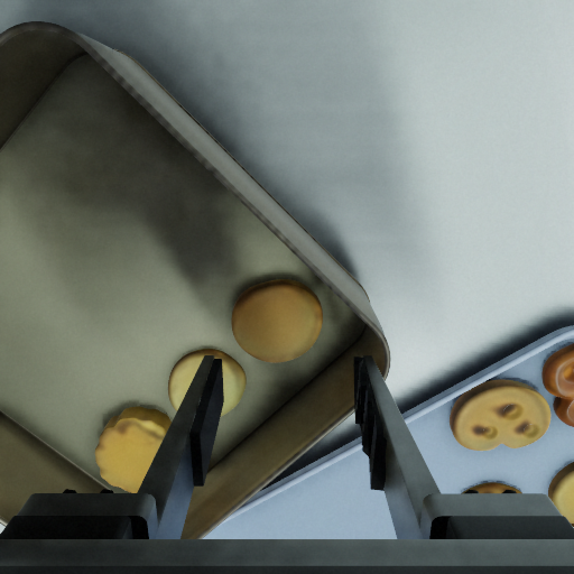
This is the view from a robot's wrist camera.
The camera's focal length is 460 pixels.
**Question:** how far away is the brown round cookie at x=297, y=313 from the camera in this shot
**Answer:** 21.9 cm

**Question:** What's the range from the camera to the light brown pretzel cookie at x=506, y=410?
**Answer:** 23.9 cm

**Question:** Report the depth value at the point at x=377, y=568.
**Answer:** 7.7 cm

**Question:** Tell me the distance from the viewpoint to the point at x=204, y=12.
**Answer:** 19.4 cm

